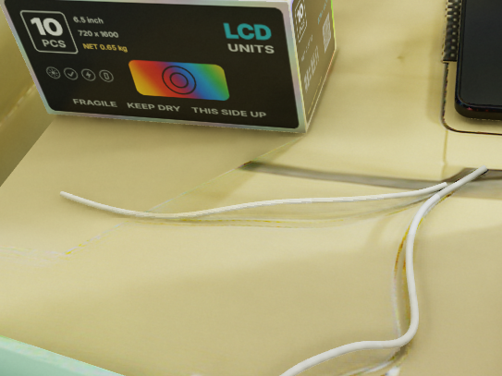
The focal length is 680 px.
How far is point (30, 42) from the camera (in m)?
0.424
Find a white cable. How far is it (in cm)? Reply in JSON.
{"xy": [436, 188], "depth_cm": 37.5}
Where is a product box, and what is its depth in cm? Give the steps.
Location: (80, 28)
Endpoints: (9, 25), (334, 29)
Span in the image = sqrt((334 - 9)**2 + (29 - 25)**2) = 325 px
Physical span ~ 20.3 cm
Distance = focal length * physical span / span in the image = 680 * 20.3 / 325 = 42.5 cm
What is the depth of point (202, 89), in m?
0.419
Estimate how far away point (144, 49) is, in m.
0.408
